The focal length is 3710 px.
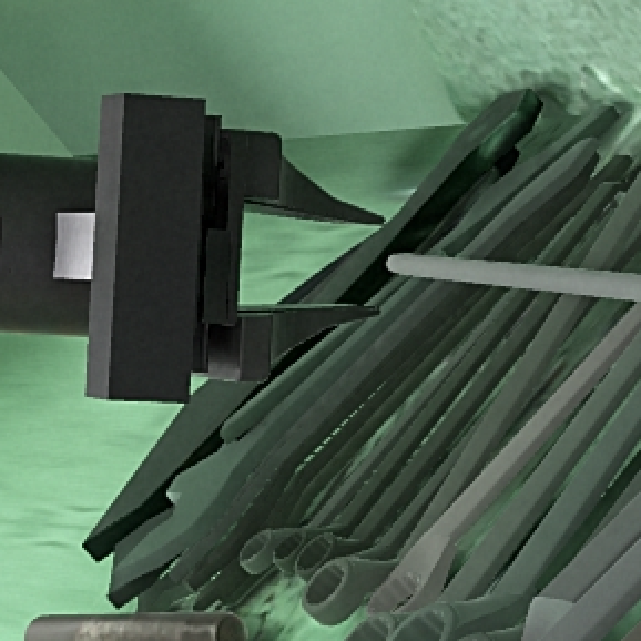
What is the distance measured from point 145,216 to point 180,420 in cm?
41.2

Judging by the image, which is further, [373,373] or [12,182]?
[373,373]

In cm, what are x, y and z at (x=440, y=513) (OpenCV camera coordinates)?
(4.2, 6.8, 131.1)

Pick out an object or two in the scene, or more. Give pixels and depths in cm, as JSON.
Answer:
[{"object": "ring spanner", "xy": [486, 560], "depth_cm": 126.5}]

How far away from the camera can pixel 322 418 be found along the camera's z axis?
141.9 cm

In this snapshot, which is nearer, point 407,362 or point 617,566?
point 617,566

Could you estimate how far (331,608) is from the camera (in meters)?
1.28

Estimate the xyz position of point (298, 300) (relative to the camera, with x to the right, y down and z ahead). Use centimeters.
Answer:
(-0.9, -0.8, 153.9)

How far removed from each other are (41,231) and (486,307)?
321mm

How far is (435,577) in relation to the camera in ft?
4.19

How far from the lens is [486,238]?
1.45 meters

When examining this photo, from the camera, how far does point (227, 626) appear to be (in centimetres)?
133.3

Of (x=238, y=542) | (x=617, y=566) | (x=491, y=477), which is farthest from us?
(x=238, y=542)

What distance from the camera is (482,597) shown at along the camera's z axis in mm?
1243

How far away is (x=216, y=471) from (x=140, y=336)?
0.33 metres

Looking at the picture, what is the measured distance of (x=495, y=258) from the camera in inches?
56.74

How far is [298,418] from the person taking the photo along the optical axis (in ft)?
4.67

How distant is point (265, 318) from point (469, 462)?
0.19 metres
